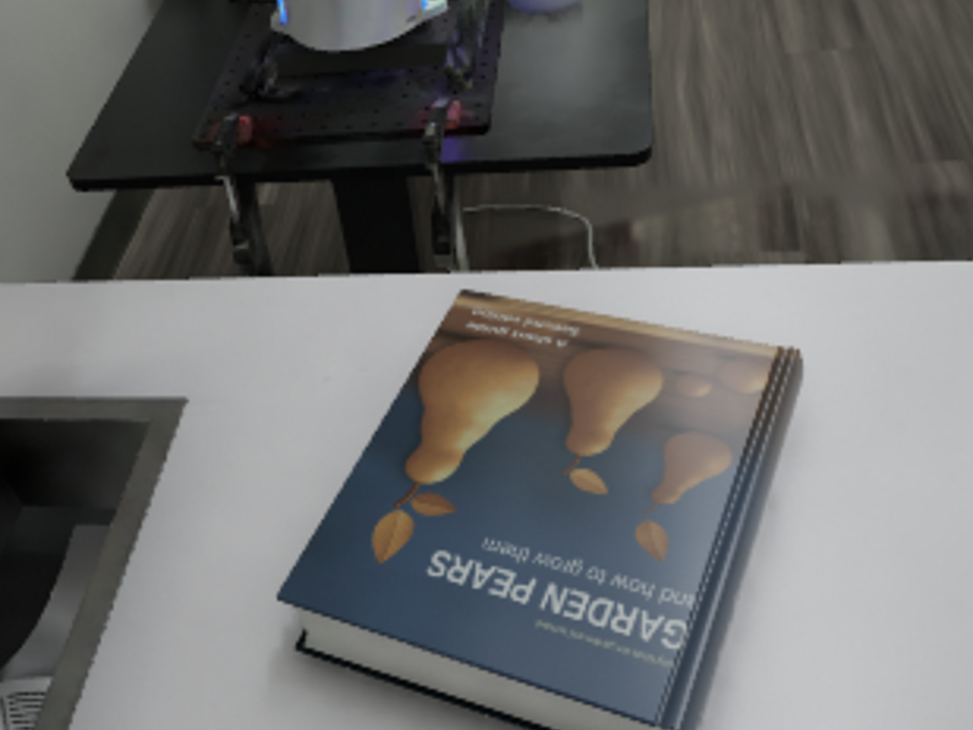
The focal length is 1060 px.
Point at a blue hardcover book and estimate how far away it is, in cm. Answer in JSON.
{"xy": [587, 612], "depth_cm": 47.0}
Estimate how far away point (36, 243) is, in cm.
196.2
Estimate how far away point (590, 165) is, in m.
0.983
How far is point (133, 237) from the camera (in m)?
2.330
